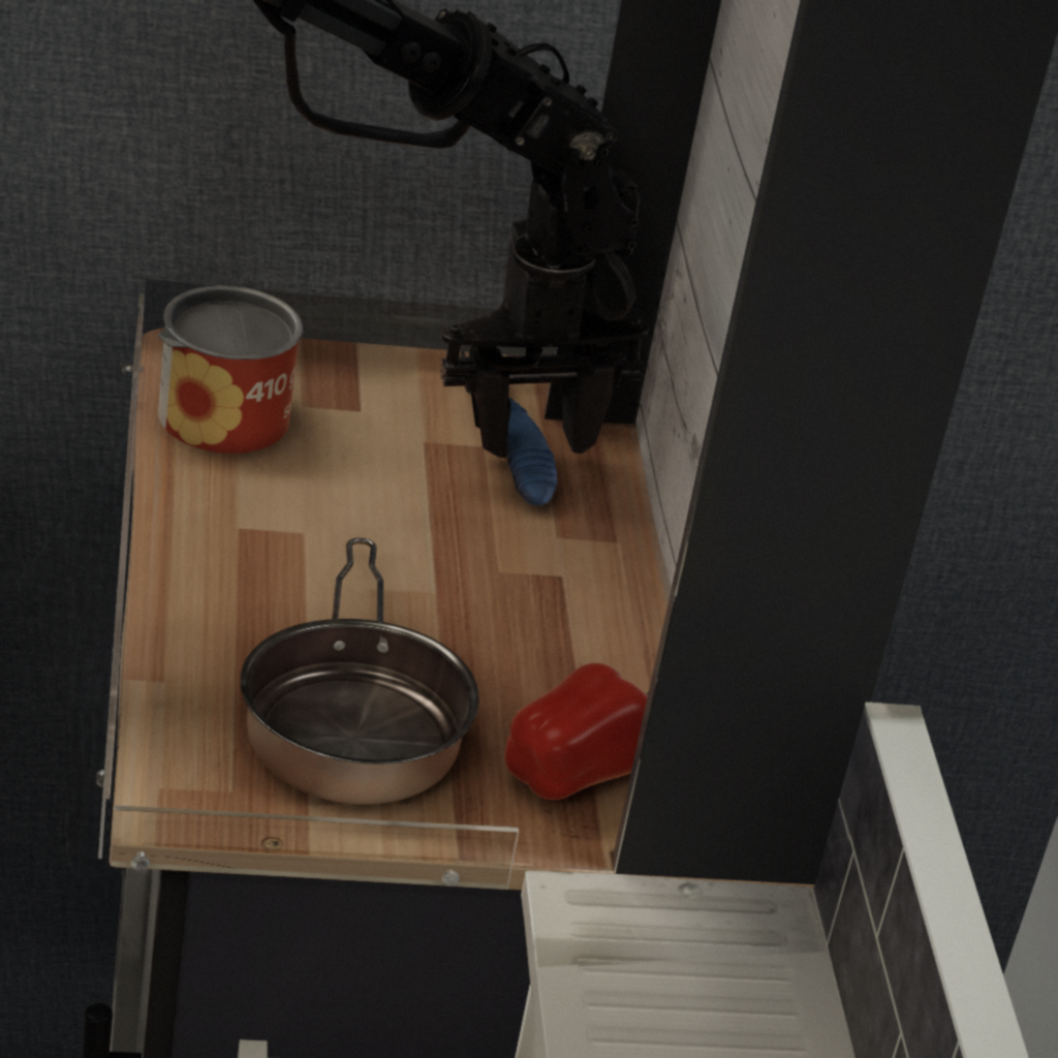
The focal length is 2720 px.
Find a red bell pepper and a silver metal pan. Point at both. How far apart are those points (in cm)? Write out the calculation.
Red bell pepper: at (565, 760), depth ≈ 111.9 cm
Silver metal pan: at (344, 707), depth ≈ 117.2 cm
Gap in the image plane ≈ 9.6 cm
Depth gap = 117.2 - 111.9 = 5.3 cm
Distance = sqrt(gap in the image plane^2 + depth gap^2) = sqrt(9.6^2 + 5.3^2) = 11.0 cm
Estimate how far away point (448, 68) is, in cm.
118.2
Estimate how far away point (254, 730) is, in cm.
112.8
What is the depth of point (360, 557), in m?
1.27
